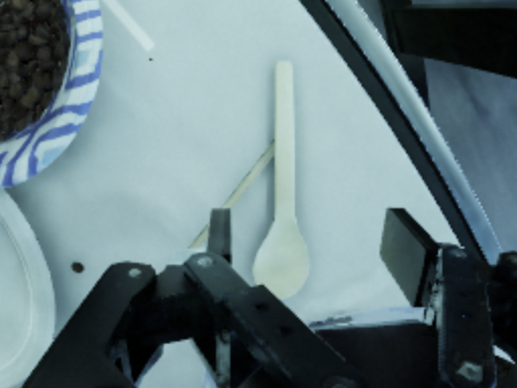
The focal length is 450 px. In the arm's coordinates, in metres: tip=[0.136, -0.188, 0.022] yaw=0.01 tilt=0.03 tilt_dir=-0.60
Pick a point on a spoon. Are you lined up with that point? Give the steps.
Spoon: at (287, 257)
Spot straight below the gripper: (274, 158)
Offset right in the image ≈ 0.012 m
Offset up in the image ≈ -0.067 m
Image right, in the arm's axes = (cos(yaw), sin(yaw)) = (cos(0.01), sin(0.01)) = (1.000, 0.010)
Image up, in the arm's axes = (-sin(yaw), cos(yaw)) = (-0.010, 1.000)
Move = offset right × image right + offset up × image up = 0.012 × (1.000, 0.010) + (-0.067) × (-0.010, 1.000) = (0.013, -0.067) m
Goal = tip + move = (0.136, -0.188) + (0.013, -0.067) = (0.149, -0.255) m
Length of the move = √(0.013² + (-0.067)²) = 0.068 m
Lined up (within 0.02 m)? 0.068 ≥ 0.02, so no
